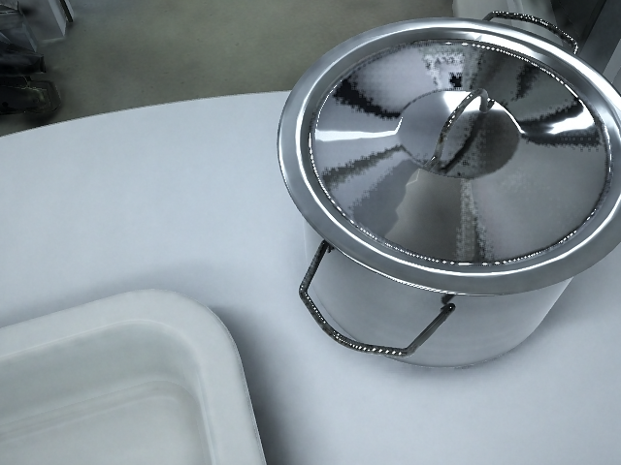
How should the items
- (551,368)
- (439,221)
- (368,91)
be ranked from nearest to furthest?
(439,221) → (368,91) → (551,368)

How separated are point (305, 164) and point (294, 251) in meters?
0.068

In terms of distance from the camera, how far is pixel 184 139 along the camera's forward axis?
0.263m

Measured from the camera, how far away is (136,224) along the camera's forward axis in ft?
0.791

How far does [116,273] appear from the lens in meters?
0.230

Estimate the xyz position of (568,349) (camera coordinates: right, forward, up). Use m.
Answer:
(0.086, 0.209, -0.039)

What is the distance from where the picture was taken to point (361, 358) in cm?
21.0

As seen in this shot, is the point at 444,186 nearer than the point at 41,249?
Yes

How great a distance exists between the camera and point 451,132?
6.75 inches

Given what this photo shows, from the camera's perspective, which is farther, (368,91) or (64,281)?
(64,281)

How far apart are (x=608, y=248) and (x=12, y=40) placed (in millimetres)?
1407

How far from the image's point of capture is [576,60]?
0.611ft

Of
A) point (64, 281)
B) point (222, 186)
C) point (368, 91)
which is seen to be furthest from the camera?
point (222, 186)

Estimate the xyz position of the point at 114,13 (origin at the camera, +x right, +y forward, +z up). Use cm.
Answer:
(-44.3, 141.0, 49.5)

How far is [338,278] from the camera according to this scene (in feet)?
0.599

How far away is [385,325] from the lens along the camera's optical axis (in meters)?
0.185

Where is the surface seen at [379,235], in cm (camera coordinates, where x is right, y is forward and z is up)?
(1.8, 15.8, -0.1)

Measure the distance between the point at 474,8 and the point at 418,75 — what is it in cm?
107.7

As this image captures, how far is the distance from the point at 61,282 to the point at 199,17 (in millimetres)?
1278

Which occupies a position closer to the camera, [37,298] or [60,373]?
[60,373]

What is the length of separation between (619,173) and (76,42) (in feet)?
4.572

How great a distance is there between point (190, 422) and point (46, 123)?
1182mm

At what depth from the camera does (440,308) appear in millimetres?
165
